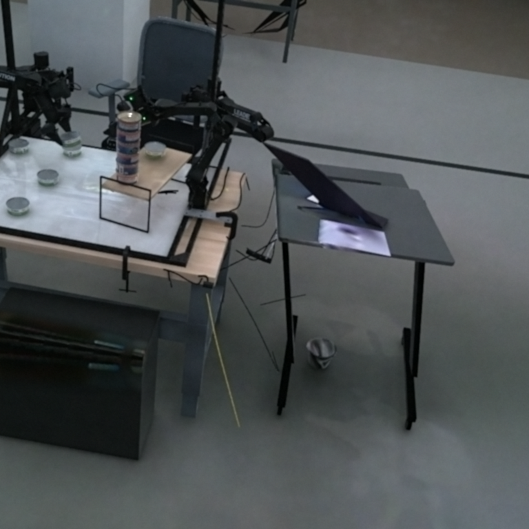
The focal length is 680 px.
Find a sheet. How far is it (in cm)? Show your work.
Position in the image: (378, 245)
Edges: (319, 230), (387, 244)
Size in the image = √((387 − 319)² + (244 − 230)²) = 69 px
Real size ≈ 23.5 cm
Depth = focal length × real size / size in the image = 680 × 23.5 / 69 = 231.6 cm
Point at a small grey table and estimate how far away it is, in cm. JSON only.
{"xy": [412, 229], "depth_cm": 243.1}
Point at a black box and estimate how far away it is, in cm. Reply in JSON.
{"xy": [103, 402], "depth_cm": 250.1}
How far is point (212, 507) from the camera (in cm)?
253.1
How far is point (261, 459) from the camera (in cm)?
272.4
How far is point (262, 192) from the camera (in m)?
4.41
